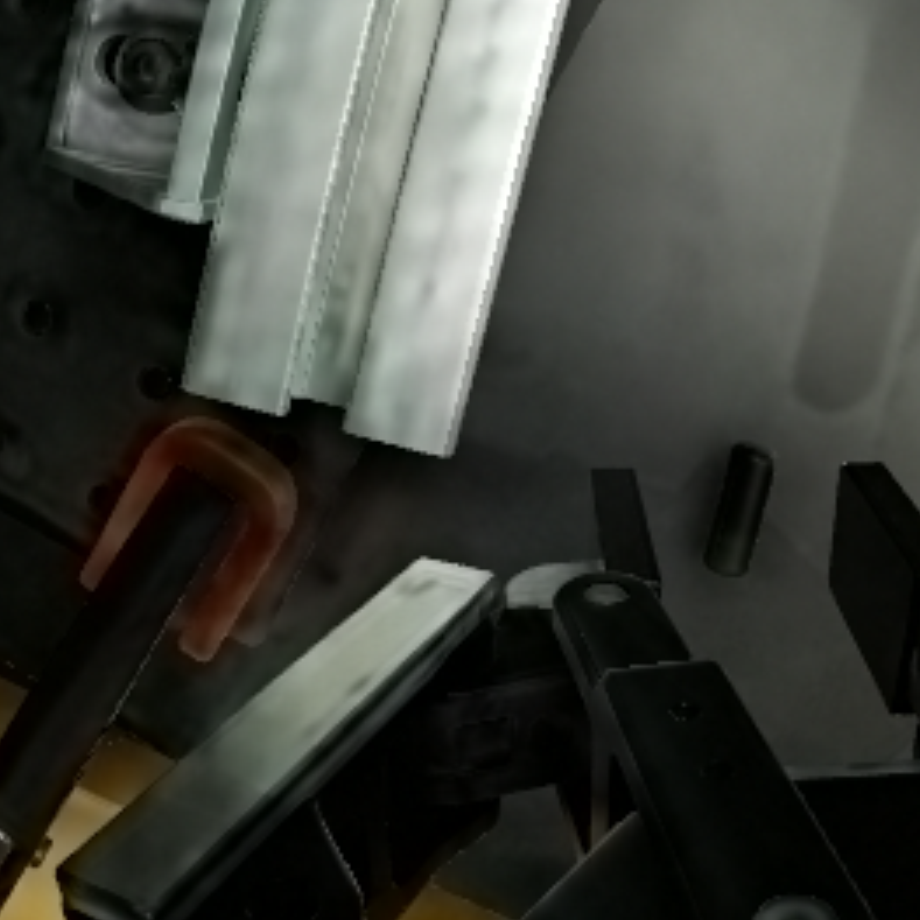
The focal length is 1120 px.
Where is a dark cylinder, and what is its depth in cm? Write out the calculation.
Pixel: (757, 460)
Edges: (724, 576), (757, 444)
Span in pixels = sqrt((757 - 724)^2 + (576 - 444)^2) = 136 px
Actual span: about 2.5 cm
Distance = focal length * actual span / span in pixels = 1120 * 2.5 / 136 = 20.6 cm
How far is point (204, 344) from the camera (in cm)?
15.0
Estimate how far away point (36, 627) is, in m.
0.219
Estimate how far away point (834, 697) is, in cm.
21.5
